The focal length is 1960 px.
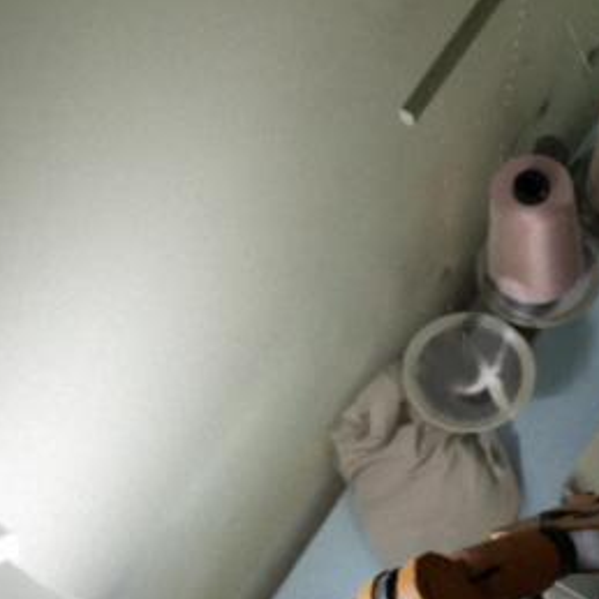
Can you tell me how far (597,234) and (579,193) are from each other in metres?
0.05

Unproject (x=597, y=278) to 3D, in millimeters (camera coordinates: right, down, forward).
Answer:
(301, -21, 1996)

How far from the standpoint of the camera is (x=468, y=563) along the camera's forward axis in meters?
1.41

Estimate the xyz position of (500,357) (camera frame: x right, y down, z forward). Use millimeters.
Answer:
(201, 58, 1978)

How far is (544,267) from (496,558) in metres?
0.56

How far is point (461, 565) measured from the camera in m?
1.41

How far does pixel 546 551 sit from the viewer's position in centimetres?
146.1

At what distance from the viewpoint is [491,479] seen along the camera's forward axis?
78.23 inches

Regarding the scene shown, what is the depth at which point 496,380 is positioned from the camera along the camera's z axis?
6.452 feet

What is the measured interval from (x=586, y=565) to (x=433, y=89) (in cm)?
37.8

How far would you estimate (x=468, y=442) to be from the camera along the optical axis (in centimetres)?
198.1

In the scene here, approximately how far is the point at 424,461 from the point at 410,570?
607 millimetres

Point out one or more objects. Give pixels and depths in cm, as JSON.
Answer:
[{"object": "large pink thread cone", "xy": [526, 241], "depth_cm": 188.0}, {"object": "round thread stand", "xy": [477, 357], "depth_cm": 198.0}]

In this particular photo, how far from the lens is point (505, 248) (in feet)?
6.27

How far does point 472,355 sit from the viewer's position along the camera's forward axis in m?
1.98
